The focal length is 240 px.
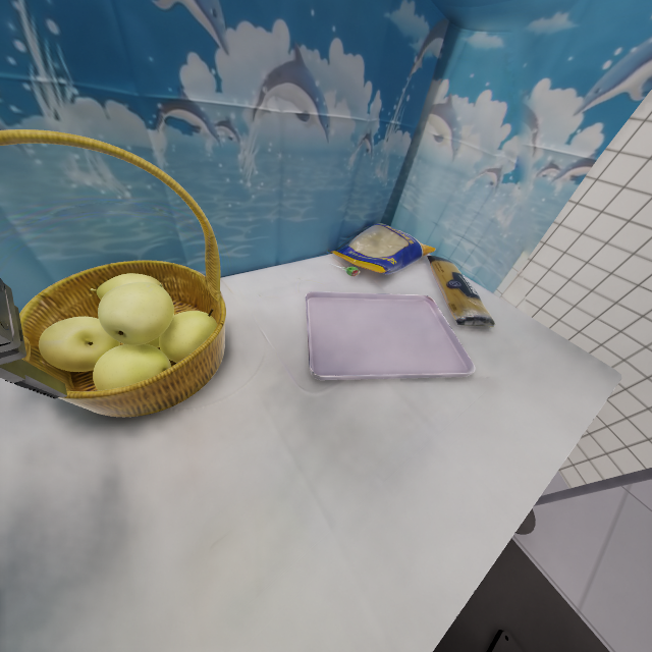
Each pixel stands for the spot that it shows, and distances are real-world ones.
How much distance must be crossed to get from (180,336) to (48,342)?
0.471ft

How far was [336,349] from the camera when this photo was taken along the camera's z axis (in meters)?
0.438

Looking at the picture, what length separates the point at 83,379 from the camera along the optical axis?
34.1 cm

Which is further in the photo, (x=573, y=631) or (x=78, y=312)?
(x=573, y=631)

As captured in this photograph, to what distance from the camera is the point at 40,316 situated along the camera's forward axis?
338mm

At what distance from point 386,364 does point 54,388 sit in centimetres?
40.1

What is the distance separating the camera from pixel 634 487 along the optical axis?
1.061m

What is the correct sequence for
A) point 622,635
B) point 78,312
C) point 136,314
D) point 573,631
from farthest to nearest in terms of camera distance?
point 622,635
point 573,631
point 78,312
point 136,314

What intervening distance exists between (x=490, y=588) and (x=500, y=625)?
5.2 cm

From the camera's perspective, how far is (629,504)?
3.311 feet

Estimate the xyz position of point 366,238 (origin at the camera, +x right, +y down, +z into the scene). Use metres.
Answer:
(0.110, -0.239, 0.667)

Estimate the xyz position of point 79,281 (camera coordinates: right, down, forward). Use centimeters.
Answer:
(-39.0, -7.0, 38.5)

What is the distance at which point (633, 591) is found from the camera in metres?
0.821

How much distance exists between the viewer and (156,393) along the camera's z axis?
296 millimetres

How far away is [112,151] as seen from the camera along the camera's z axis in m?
0.231

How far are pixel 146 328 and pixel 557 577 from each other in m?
1.415

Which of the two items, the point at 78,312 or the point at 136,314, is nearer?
the point at 136,314

